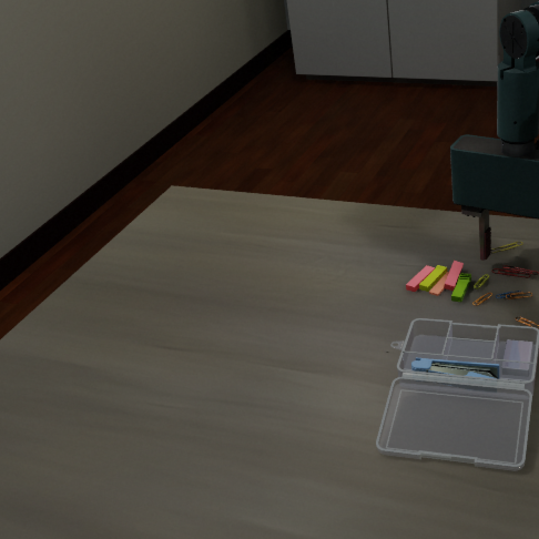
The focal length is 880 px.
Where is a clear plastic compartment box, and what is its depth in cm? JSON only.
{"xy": [458, 428], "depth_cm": 87.3}
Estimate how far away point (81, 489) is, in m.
0.868
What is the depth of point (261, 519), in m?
0.810
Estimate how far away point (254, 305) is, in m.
1.111
